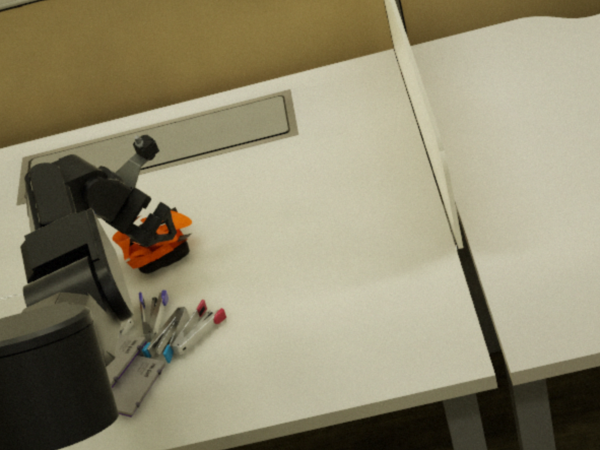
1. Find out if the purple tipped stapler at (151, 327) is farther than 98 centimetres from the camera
Yes.
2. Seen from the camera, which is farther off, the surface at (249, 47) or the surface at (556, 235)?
The surface at (249, 47).
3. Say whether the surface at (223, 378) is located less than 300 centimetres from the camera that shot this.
Yes.
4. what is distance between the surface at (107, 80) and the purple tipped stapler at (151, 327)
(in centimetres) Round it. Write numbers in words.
Sixty-two centimetres.
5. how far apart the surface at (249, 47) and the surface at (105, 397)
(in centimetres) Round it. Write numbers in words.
One hundred twenty centimetres.
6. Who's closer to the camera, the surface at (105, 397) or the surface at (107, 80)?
The surface at (105, 397).
